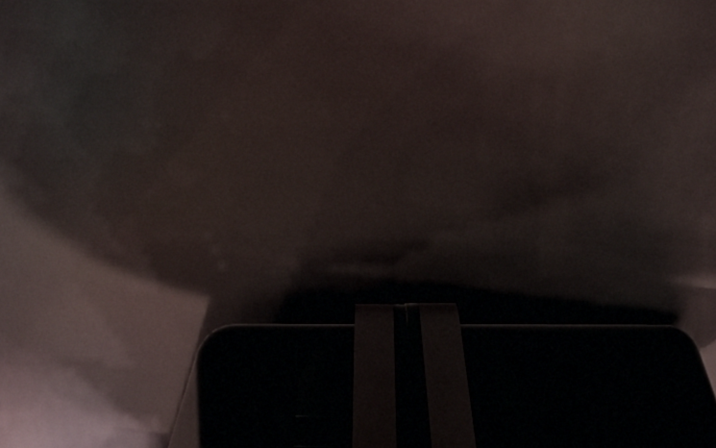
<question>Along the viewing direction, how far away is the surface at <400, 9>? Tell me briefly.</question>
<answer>Estimated at 8.7 cm.</answer>
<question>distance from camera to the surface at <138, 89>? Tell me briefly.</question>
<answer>About 9.7 cm.</answer>
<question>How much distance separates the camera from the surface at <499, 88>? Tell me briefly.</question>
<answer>The camera is 9.8 cm from the surface at <499, 88>.</answer>
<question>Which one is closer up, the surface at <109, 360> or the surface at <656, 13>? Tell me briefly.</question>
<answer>Pretty sure it's the surface at <656, 13>.</answer>
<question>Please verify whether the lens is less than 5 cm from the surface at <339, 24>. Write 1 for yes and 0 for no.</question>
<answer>0</answer>
